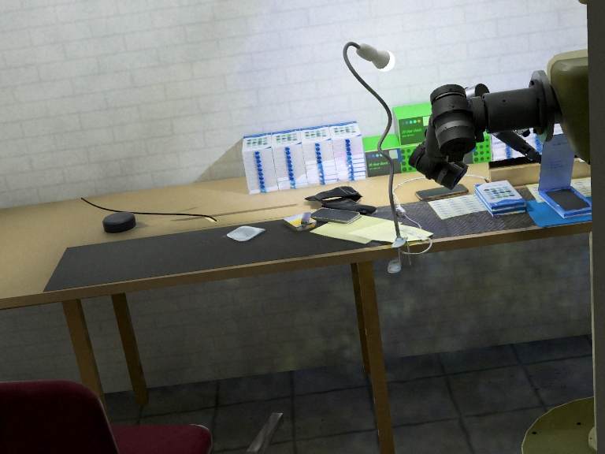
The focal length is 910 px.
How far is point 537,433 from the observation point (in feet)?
8.267

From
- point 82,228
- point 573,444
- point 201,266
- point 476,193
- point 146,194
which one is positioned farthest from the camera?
point 146,194

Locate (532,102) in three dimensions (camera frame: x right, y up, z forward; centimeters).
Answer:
(52.2, 28.3, 205.7)

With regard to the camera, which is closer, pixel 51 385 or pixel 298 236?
pixel 51 385

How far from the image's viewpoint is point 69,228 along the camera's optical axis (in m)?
3.133

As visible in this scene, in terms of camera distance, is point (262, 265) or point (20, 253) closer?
point (262, 265)

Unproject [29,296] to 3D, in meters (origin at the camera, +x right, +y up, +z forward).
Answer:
(-0.793, -0.203, 2.637)

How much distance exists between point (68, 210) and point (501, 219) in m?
1.584

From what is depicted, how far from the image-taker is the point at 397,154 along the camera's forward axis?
318.0cm

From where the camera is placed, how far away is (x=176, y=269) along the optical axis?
266.3 centimetres

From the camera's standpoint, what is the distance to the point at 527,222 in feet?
8.624

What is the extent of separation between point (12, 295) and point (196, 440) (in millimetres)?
705

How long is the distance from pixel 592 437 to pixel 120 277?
139.9 centimetres

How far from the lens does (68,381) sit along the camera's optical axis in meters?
1.875

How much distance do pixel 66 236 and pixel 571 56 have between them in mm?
1770

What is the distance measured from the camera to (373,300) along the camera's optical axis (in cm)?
283.6

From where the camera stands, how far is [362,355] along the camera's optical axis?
3.584 m
